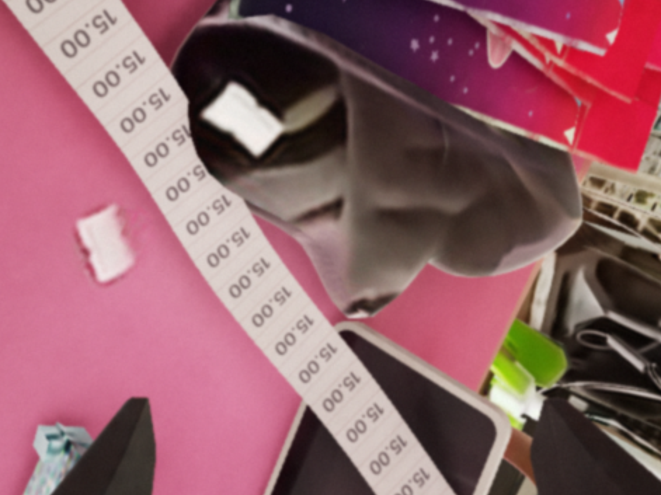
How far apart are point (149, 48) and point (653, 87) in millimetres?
253

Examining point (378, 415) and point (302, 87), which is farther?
point (378, 415)

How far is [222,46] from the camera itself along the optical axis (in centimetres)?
17.5

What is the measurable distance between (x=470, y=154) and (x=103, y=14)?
0.469 ft

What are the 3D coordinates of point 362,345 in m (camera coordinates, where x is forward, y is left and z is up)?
(0.261, -0.012, -0.036)

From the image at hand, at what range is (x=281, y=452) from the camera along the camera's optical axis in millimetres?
274

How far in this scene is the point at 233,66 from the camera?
175mm

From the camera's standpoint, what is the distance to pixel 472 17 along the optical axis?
0.24 m

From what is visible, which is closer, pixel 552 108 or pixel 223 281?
pixel 223 281

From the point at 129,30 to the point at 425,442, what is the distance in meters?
0.17

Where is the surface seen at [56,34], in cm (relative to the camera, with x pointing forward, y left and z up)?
(15.0, 6.2, 4.9)

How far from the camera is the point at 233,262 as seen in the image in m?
0.20

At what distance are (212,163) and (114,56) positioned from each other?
0.130ft

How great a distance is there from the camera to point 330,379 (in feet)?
0.73

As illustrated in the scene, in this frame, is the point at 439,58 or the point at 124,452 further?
the point at 439,58

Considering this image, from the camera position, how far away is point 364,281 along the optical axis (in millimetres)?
238

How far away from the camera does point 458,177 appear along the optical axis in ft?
0.81
